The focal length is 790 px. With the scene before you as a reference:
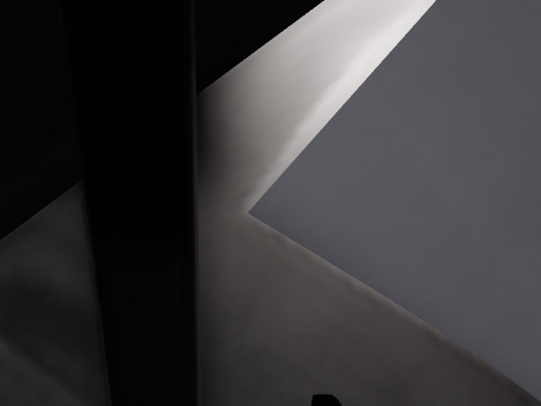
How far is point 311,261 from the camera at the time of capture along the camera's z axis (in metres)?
0.183

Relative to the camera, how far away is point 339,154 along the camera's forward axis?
0.541ft

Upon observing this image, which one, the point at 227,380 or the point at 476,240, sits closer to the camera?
the point at 476,240

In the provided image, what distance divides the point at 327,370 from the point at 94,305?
60 mm

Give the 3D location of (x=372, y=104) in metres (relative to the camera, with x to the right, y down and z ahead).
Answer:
(0.020, -0.020, 0.159)

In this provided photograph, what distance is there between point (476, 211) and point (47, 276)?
0.097m

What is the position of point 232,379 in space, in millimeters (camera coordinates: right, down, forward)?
(-10, 44, 201)

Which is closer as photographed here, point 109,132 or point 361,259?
point 109,132

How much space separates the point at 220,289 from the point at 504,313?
6.5 centimetres

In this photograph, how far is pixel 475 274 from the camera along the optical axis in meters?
0.178

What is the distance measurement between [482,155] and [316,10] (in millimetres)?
46

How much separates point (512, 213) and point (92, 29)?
0.095 meters

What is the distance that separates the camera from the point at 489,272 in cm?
17.8

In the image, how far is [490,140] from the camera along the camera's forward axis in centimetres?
16.2

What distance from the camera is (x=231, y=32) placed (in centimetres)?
17.7

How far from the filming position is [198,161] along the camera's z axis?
0.553 ft

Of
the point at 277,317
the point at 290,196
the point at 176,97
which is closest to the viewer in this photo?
the point at 176,97

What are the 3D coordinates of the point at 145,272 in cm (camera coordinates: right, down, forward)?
(-2.6, 1.4, 16.2)

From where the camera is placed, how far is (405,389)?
205 mm

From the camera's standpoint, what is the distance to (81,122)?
0.146m

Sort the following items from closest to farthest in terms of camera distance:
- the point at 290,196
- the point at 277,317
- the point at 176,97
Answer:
the point at 176,97, the point at 290,196, the point at 277,317

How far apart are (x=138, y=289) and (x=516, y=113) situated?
84 millimetres

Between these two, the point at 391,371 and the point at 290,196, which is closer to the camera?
the point at 290,196
